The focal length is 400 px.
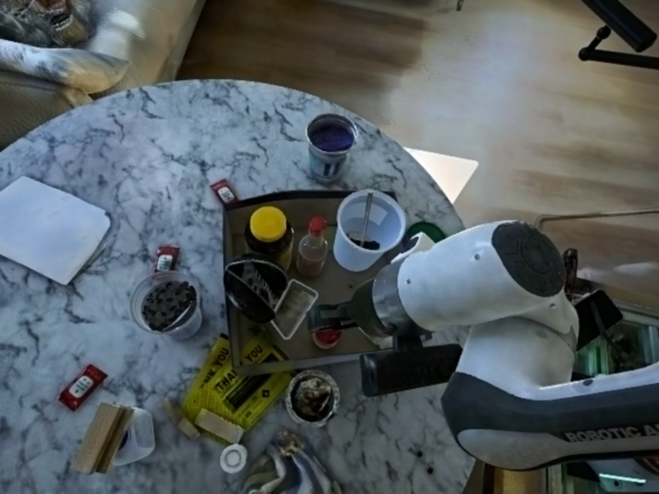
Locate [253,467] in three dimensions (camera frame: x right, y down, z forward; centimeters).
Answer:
(-11.5, 33.6, 61.5)

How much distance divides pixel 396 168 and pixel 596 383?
67.1 centimetres

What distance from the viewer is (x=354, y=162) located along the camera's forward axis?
0.89 m

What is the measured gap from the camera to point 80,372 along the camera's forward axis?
0.65m

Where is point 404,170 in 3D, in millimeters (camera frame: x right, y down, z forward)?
(165, -170, 893)

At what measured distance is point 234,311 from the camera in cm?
69.0

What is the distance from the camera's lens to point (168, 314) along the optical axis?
0.62m

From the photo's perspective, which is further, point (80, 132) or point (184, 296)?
point (80, 132)

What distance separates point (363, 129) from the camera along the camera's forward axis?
3.036 feet

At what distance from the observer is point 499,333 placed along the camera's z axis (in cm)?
37.0

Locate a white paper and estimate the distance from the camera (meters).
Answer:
[84, 233], 0.741 meters

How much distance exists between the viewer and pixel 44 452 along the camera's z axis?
23.82 inches

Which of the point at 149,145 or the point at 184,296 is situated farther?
the point at 149,145

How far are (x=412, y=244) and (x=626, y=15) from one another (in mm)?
657

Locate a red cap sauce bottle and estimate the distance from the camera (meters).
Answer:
(308,260), 0.686 meters

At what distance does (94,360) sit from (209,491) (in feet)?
0.92

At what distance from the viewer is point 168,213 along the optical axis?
2.568 ft

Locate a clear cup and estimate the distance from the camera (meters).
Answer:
(191, 312), 0.593 meters

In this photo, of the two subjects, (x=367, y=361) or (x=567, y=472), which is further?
(x=567, y=472)

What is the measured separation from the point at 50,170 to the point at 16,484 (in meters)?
0.54

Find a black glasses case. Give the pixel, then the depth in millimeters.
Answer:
[265,313], 613 millimeters
